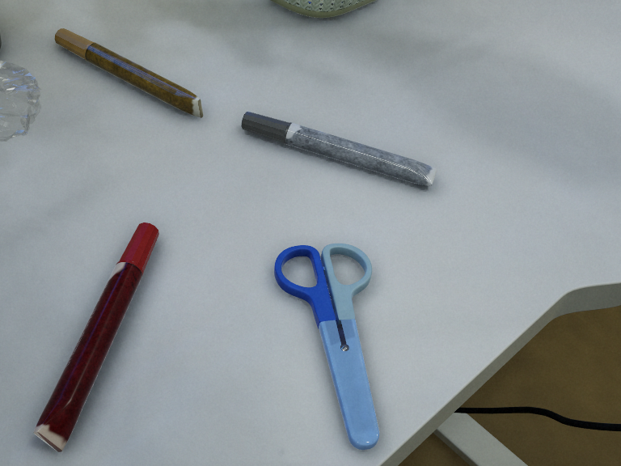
- How long would a straight line from the blue scissors at x=322, y=302 to the brown tube at x=164, y=94 be?
- 198 mm
- How far from the camera would you say pixel x=43, y=46 is?
- 526 mm
- From where this photo was taken, how far away is the blue scissors at x=322, y=302?
- 372 mm
- How do the dark red tube at x=69, y=413 and pixel x=412, y=98 compare, which is closer to the camera?
- the dark red tube at x=69, y=413
- Please tell me the depth of the brown tube at x=164, y=94 as seen from the camera.
- 482 mm
- Estimate how far from the lens the grey tube at x=385, y=159 is.
- 453 mm
- Looking at this photo, what's the depth of pixel x=191, y=309?
- 370 mm
